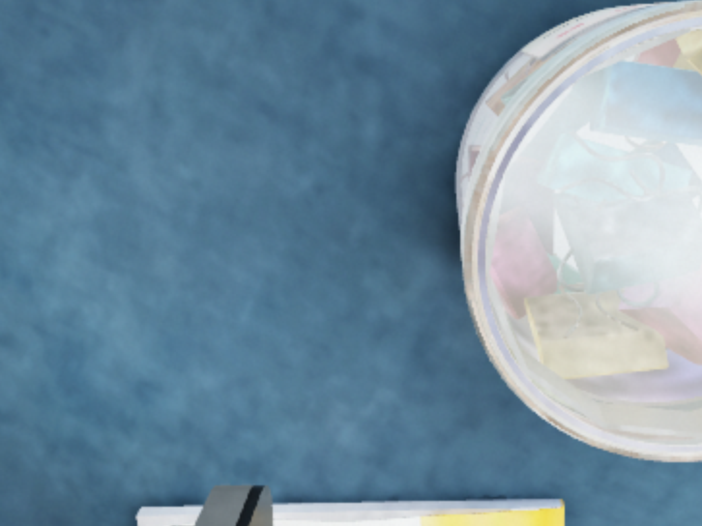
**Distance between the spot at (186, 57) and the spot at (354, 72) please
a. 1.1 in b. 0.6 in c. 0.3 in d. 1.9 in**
d

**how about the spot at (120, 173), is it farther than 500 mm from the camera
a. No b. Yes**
a

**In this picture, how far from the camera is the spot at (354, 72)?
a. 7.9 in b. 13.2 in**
a

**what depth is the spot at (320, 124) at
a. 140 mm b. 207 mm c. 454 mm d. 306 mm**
b

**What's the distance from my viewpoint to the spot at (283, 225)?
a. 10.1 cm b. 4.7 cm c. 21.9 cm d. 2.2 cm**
c

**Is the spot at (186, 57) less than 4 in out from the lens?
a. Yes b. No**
b

